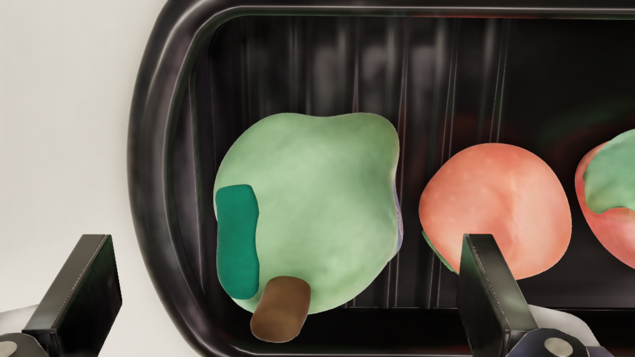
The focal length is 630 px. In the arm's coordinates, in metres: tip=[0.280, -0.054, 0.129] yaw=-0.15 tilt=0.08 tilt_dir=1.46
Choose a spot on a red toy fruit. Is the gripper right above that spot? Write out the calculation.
Red toy fruit: at (513, 186)
Going straight down, the gripper lands at: (298, 155)
Gap right in the picture ~ 0.072 m
Gap up in the picture ~ 0.000 m
Picture right, in the arm's axes = (cos(yaw), sin(yaw)) = (cos(-0.15), sin(-0.15)) = (0.989, -0.149)
Picture up, in the arm's axes = (-sin(yaw), cos(yaw)) = (0.149, 0.989)
Move = gap right * picture right + gap up * picture up = 0.072 * (0.989, -0.149) + 0.000 * (0.149, 0.989) = (0.071, -0.011) m
New position = tip + move = (0.280, -0.054) + (0.071, -0.011) = (0.351, -0.065) m
Length of the move = sqrt(0.071**2 + (-0.011)**2) = 0.072 m
Lined up (within 0.02 m)? 0.072 >= 0.02, so no
